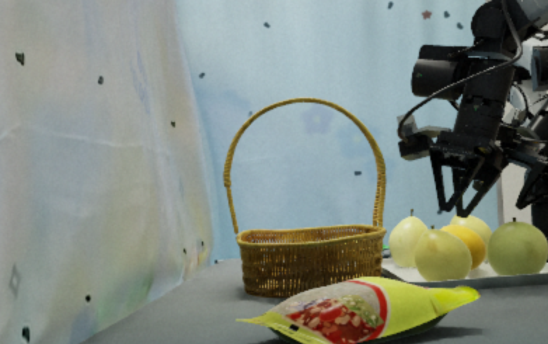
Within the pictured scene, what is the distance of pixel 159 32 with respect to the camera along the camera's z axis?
109.2 cm

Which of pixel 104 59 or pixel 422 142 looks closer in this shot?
pixel 104 59

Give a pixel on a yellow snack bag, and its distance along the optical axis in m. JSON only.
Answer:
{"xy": [376, 312], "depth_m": 0.562}

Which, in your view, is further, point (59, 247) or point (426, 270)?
point (426, 270)

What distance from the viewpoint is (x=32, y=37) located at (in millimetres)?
588

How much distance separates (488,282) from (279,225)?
750 millimetres

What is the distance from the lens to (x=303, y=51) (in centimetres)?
152.7

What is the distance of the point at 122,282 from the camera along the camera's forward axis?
2.656 ft

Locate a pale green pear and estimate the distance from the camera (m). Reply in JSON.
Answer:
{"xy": [505, 246], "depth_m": 0.838}

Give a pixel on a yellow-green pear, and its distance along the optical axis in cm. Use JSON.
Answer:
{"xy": [446, 264], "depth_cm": 82.8}

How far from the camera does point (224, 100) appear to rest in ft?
5.072

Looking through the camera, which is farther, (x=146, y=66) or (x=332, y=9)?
(x=332, y=9)

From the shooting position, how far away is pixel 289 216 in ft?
4.967

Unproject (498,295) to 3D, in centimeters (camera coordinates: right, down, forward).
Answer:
(27.4, 15.2, 76.7)

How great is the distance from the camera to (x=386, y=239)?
145.7 cm

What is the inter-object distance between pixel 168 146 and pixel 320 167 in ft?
1.500

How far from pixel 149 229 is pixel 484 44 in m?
0.526

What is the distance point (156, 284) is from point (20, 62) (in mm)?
495

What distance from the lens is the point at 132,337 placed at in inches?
26.47

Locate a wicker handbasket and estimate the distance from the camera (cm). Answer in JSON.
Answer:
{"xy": [325, 264], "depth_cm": 83.6}

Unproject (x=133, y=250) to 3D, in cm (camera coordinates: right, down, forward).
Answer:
(-19.5, 10.9, 84.6)
